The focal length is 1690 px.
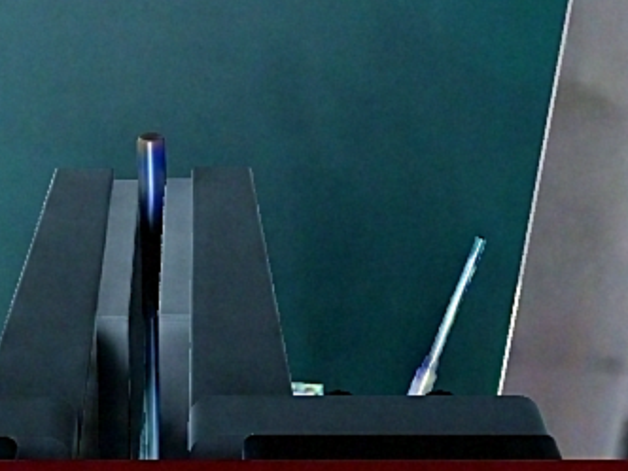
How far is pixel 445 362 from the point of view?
0.37 meters

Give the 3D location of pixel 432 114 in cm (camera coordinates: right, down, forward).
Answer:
(2.4, -2.5, 34.6)

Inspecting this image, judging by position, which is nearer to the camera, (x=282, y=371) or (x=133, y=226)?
(x=282, y=371)

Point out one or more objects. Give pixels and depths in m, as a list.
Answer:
- thin rod (424, 386): 0.366 m

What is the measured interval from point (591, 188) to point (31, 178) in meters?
0.88

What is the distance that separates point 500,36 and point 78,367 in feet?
0.69

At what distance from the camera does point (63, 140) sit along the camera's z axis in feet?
1.13

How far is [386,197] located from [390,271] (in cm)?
1.7

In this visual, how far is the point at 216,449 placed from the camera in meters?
0.13

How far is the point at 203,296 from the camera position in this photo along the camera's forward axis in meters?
0.16

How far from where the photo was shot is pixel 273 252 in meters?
0.36

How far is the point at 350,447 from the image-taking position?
0.411 ft

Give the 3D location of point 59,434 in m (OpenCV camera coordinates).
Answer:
(-0.019, 0.015, 0.126)

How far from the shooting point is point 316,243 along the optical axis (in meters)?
0.36

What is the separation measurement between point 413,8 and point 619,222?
889 mm

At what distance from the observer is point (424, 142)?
0.35m

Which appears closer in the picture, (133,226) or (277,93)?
(133,226)

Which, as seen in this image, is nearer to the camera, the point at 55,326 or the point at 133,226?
the point at 55,326
